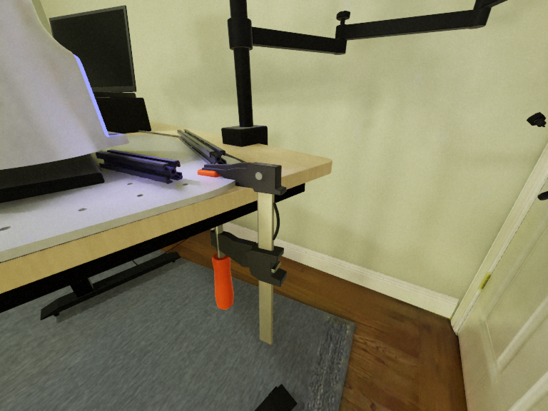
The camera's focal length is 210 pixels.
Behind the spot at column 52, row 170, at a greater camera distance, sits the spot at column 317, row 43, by 22.2 centimetres.
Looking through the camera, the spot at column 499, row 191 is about 81.7 centimetres away.
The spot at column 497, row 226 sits 86.1 centimetres from the camera.
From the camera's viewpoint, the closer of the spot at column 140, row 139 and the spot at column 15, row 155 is the spot at column 15, row 155.
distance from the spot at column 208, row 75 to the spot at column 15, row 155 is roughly 136.8 centimetres
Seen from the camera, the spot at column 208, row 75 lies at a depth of 128.6 centimetres.
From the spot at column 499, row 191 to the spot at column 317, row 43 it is 90.6 centimetres.
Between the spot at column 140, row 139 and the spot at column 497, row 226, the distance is 127.5 centimetres.
